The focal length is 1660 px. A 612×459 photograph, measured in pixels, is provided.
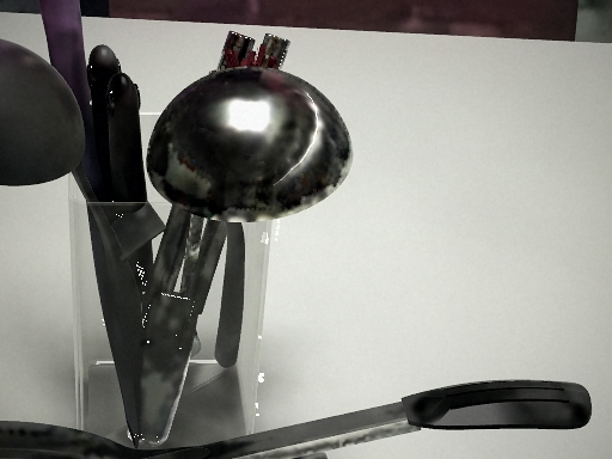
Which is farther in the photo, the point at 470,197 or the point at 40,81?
the point at 470,197

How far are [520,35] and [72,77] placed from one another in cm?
82.4

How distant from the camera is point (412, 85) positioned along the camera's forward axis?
1.352m

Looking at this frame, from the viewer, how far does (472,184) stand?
3.963ft

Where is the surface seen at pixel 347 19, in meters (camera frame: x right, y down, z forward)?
(0.039, -0.201, 1.591)

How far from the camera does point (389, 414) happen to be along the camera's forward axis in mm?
839

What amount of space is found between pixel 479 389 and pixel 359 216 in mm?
329

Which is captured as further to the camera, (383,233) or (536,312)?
(383,233)

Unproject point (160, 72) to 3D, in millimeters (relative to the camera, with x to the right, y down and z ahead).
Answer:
(-117, -127, 1343)

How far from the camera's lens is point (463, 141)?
1.268 meters

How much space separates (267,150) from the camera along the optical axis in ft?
2.211

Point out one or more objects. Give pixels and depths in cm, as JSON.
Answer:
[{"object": "black utensil", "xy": [124, 121], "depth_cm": 83.8}, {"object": "silver ladle", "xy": [264, 152], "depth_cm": 67.4}]

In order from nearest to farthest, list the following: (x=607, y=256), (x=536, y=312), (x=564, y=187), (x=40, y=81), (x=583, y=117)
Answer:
(x=40, y=81) < (x=536, y=312) < (x=607, y=256) < (x=564, y=187) < (x=583, y=117)

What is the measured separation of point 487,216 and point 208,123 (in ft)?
1.693

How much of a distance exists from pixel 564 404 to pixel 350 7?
0.811 meters

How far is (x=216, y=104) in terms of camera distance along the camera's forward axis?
26.93 inches

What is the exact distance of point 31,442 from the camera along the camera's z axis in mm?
853

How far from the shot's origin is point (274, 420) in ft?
3.091
